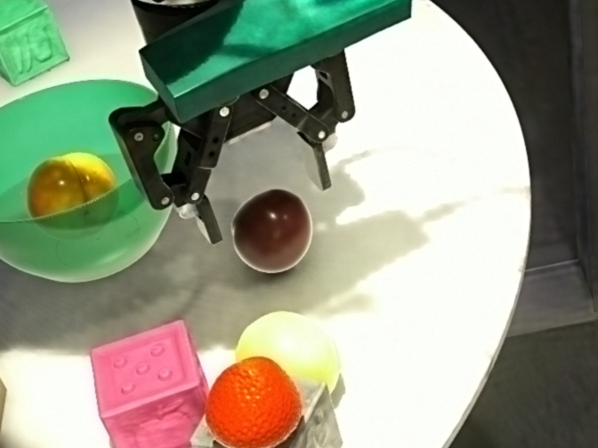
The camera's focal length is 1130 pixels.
more distant of the pink block at (154,428) / the green block at (28,51) = the green block
distance between the round fruit at (260,395) and the green block at (28,51) = 531 mm
the dark red plum physical width = 51 mm
the round fruit at (260,395) width = 46 mm
Euclidean distance the pink block at (154,428) to the dark red plum at (265,225) = 153 mm
